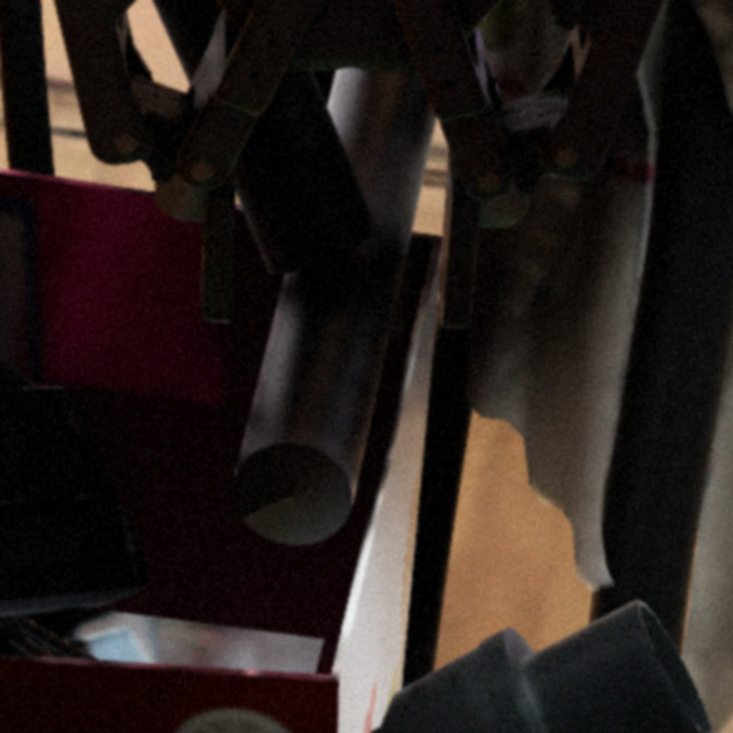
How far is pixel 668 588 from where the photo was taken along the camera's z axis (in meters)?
1.48

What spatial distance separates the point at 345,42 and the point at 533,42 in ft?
1.13

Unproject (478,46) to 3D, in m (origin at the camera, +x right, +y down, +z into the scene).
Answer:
(0.026, -0.074, 1.086)

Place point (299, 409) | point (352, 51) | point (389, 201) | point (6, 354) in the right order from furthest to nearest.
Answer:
point (6, 354) → point (389, 201) → point (299, 409) → point (352, 51)

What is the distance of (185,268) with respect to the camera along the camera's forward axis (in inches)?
54.50

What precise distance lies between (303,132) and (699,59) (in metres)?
0.18

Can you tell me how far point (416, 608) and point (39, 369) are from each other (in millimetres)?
173

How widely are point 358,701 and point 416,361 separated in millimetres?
103

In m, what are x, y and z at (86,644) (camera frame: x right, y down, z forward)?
(-0.080, 0.079, 1.341)

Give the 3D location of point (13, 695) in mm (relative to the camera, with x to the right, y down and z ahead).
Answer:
(-93, 87, 1248)

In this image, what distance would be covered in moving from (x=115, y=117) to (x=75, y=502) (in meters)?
0.31

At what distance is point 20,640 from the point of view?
1292mm

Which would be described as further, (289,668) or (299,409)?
(289,668)

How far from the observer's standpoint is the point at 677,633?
1497 mm

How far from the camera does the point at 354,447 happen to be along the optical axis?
1.22m

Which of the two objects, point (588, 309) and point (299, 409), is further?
point (588, 309)

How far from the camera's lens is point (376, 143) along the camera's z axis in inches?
52.92

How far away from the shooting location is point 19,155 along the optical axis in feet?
4.80

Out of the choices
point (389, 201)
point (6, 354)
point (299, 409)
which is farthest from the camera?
point (6, 354)

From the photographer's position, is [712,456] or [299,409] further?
[712,456]

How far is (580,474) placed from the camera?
4.835 feet

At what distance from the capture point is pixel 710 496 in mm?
1489

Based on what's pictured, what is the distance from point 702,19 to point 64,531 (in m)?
0.24
